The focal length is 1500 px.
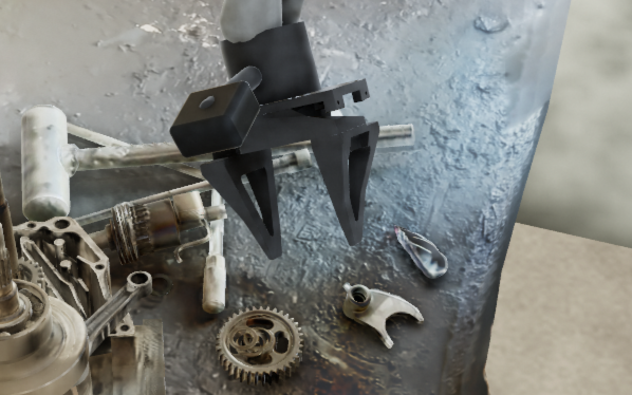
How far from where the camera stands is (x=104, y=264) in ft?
3.58

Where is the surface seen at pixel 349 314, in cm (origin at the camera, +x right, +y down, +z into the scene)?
(2.6, 9.1, 117.1)

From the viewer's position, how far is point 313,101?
0.92 meters

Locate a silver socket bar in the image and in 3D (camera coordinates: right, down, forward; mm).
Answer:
(212,277), at (-81, 62, 1175)

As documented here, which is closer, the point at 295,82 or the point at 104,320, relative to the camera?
the point at 295,82

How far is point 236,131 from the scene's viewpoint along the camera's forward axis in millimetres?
868

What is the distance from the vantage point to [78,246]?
1.13 metres

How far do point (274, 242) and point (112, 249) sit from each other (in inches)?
9.40

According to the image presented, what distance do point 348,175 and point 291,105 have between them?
0.06m

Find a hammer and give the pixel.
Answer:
(48, 132)

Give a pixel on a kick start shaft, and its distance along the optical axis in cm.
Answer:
(159,220), 118.0 cm

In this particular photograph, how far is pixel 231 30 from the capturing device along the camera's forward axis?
0.94m

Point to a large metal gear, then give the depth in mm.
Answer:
(278,363), 1128 mm

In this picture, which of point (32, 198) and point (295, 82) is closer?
point (295, 82)

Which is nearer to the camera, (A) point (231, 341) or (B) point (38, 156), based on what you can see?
(A) point (231, 341)

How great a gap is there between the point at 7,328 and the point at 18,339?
1.2 centimetres

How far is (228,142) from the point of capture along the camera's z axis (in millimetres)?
871

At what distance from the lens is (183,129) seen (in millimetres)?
875

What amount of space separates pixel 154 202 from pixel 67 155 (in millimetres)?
93

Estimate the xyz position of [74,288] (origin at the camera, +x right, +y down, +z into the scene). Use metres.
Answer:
(-0.175, 0.066, 1.092)

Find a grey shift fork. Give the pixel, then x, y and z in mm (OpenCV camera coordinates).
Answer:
[382,305], at (51, 84, 1172)

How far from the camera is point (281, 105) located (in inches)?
36.69
